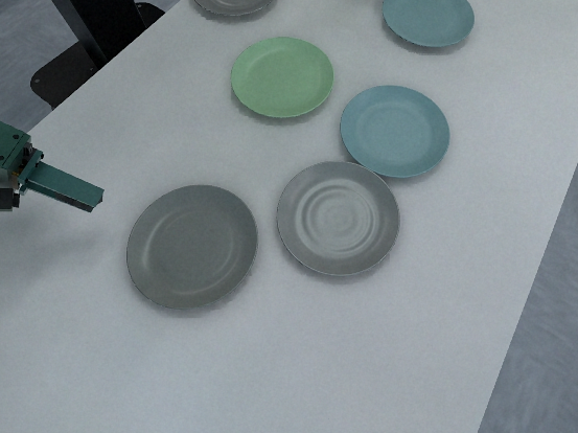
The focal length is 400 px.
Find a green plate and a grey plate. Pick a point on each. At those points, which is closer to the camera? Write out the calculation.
Green plate: at (268, 65), depth ~ 72.5 cm
Grey plate: at (169, 256), depth ~ 56.3 cm
Depths: 56.3 < 72.5
Answer: grey plate
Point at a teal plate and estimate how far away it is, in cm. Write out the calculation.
Position in the image: (424, 3)
Edges: (382, 14), (474, 14)
Size in pixels = 474 - 382 = 92 px
True size ~ 18.3 cm
Distance from the camera = focal length * true size / size in pixels = 400 * 18.3 / 92 = 79.6 cm
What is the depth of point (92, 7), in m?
0.919
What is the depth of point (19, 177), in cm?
43.3
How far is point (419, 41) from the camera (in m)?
0.759
